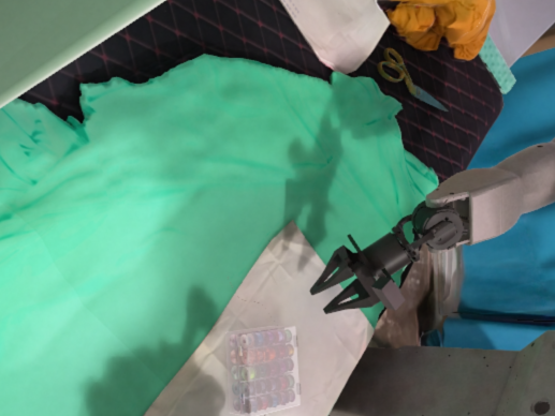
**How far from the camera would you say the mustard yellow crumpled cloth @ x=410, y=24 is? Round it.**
~1.3 meters

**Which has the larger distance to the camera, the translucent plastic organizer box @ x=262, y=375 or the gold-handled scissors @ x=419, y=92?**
The gold-handled scissors

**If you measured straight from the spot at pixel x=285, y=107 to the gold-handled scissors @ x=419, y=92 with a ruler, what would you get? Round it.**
~0.4 meters

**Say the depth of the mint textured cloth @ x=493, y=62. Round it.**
~1.6 meters

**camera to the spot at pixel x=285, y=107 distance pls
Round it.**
~1.1 meters

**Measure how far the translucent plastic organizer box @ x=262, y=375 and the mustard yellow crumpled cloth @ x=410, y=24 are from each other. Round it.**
~0.8 meters

